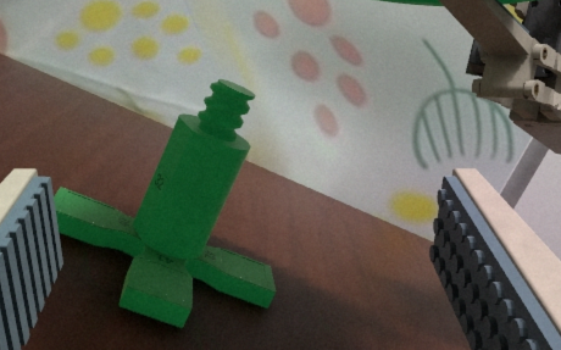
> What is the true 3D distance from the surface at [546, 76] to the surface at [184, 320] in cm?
22.5
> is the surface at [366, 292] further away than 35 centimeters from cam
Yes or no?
yes
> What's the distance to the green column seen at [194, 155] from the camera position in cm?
32.4
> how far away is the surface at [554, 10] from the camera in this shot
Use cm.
34.9
